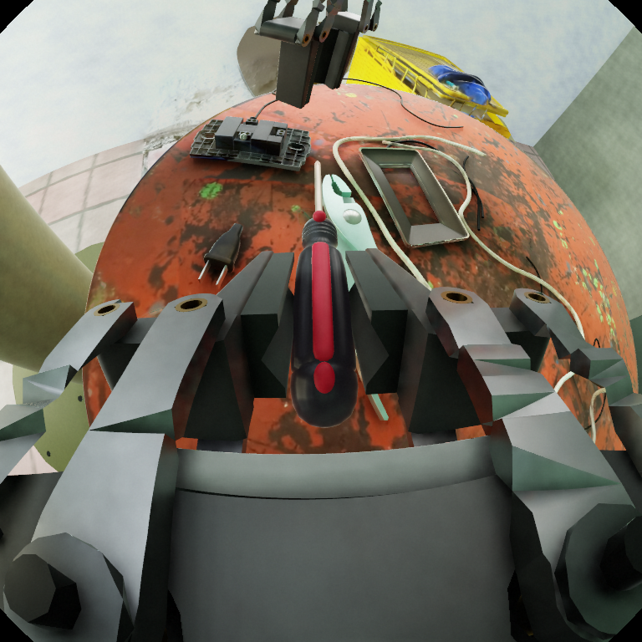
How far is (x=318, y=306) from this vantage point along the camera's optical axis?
3.66 inches

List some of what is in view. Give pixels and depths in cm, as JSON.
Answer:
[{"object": "black power plug", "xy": [215, 258], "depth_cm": 18.7}, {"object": "blue cloth", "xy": [449, 77], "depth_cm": 54.8}, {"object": "cream cable", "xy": [399, 252], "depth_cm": 22.6}, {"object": "dark grey switch faceplate", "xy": [377, 161], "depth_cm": 26.1}, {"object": "long cream cord", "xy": [384, 142], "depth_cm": 27.7}, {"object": "yellow hamper lid", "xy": [422, 59], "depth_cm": 76.7}]

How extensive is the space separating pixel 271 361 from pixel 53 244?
0.967 feet

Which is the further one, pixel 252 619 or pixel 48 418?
pixel 48 418

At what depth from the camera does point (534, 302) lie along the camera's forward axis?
47mm

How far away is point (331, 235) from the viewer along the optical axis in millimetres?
121

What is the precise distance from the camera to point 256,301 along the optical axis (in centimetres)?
6.4

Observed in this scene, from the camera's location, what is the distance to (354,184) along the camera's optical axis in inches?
9.63

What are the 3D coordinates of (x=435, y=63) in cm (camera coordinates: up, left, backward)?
(99.7, -44.6, -78.4)

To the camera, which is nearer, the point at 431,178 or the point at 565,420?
the point at 565,420

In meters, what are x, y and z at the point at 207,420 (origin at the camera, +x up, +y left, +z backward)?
(-0.019, 0.022, -0.053)

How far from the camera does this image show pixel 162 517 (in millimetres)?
17

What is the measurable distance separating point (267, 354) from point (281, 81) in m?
0.196

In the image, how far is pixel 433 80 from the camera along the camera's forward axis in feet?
1.907

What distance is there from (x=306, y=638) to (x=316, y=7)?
0.199m

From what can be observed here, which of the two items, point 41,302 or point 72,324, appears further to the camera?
point 72,324

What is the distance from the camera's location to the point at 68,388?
1.485 feet
